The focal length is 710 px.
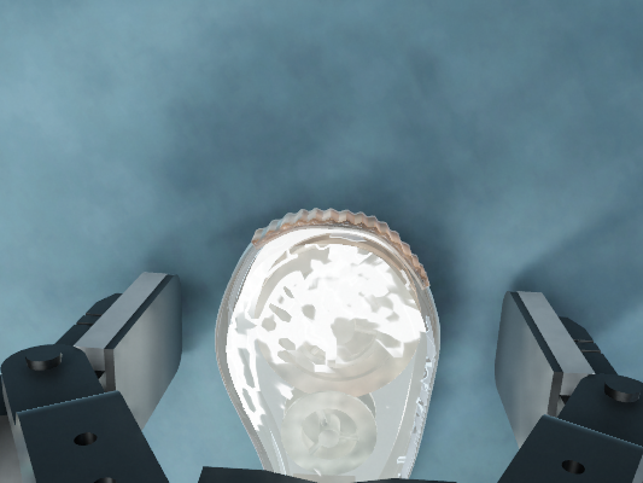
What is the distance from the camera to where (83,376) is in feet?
0.339

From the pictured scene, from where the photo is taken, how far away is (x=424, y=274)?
13.8 centimetres

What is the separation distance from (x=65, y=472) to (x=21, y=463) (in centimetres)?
1.8

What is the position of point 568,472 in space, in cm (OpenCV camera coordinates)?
(2.7, 2.5, 7.8)

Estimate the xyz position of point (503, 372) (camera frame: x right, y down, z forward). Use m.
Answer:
(0.037, 0.027, 0.145)

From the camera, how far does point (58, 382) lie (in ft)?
0.333

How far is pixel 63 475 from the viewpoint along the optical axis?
7.4 cm

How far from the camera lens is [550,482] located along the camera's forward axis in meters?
0.076

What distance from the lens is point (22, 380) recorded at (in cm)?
10.1

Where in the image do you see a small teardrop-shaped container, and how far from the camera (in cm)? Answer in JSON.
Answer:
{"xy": [350, 319], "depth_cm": 13.5}

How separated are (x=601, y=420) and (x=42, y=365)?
7.9 centimetres

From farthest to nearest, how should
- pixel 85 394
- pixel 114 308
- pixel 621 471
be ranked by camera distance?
pixel 114 308 > pixel 85 394 > pixel 621 471

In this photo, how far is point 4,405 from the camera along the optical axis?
0.104 meters

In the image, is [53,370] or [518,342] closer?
[53,370]

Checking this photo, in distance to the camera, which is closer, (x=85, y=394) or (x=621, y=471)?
(x=621, y=471)

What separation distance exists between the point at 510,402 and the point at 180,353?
0.226ft

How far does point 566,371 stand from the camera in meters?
0.113
